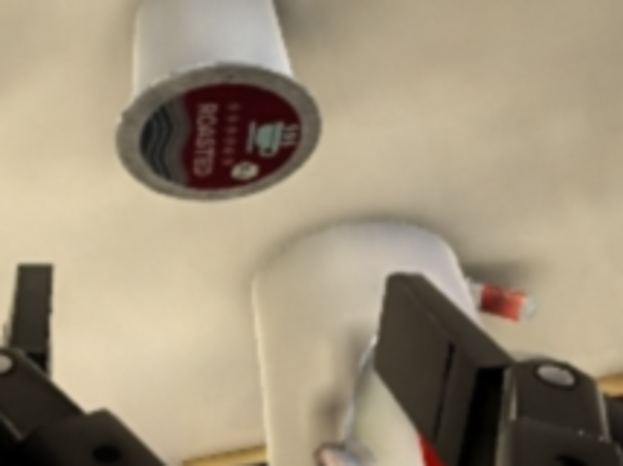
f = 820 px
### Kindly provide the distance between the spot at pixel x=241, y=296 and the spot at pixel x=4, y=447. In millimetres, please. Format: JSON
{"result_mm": 267}

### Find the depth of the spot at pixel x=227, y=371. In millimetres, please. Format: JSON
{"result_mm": 420}

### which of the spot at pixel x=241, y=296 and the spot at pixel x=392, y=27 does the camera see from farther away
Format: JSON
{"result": "spot at pixel x=241, y=296"}

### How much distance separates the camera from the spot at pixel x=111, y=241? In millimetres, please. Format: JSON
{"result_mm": 314}

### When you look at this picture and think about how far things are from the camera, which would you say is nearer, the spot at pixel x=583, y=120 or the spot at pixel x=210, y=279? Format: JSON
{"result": "spot at pixel x=583, y=120"}

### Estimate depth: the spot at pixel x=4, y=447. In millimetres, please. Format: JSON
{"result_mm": 94}

